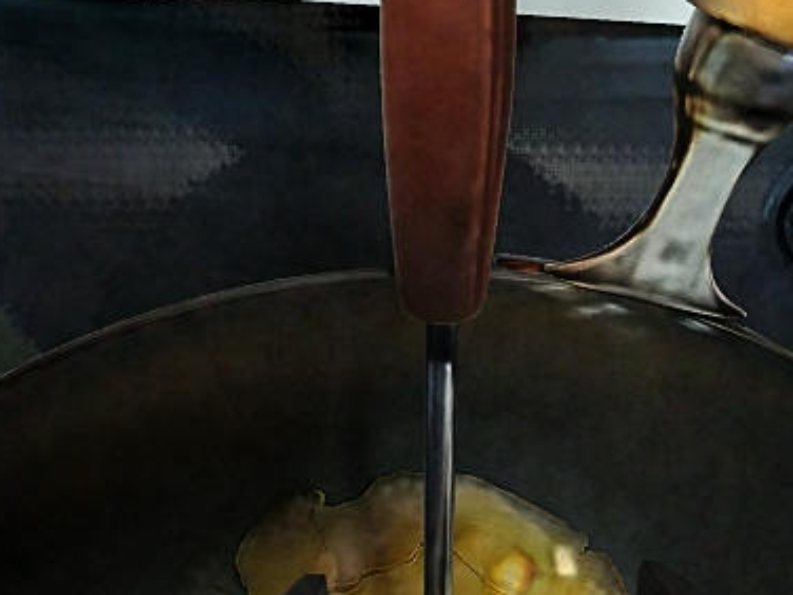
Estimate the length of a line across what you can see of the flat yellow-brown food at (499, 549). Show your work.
Physical size ≈ 3.0 cm
Edges: (483, 580), (526, 500)
Size in pixels = sqrt((526 - 483)^2 + (580 - 500)^2) = 91 px
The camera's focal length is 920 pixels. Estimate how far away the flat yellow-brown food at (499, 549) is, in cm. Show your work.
Depth = focal length * physical size / size in pixels = 920 * 3.0 / 91 = 30.3 cm
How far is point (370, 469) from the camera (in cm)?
29.7
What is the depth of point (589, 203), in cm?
34.4
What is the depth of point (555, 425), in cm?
28.1
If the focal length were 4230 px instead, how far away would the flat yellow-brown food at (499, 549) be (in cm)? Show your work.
Depth = focal length * physical size / size in pixels = 4230 * 3.0 / 91 = 139.5 cm
